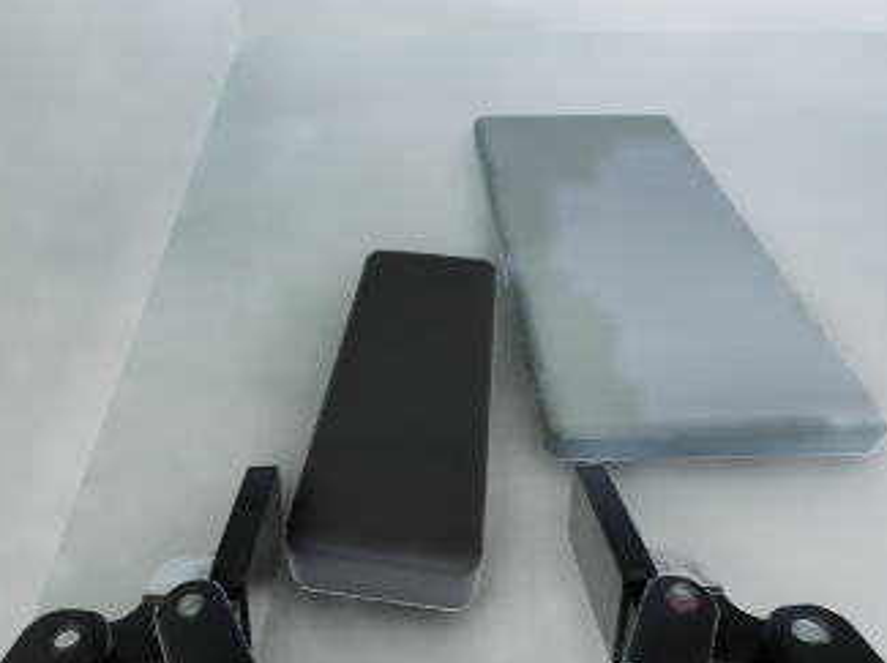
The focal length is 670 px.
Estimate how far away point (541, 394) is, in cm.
19.3
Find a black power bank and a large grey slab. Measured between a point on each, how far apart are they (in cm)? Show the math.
Black power bank: at (375, 522), depth ≈ 14.9 cm
Large grey slab: at (640, 246), depth ≈ 24.4 cm
Difference across the image ≈ 11.4 cm
Depth difference = 24.4 - 14.9 = 9.5 cm
Straight-line distance = √(difference across the image² + depth difference²) = √(11.4² + 9.5²) = 14.8 cm
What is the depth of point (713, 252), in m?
0.242
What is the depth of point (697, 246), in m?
0.245
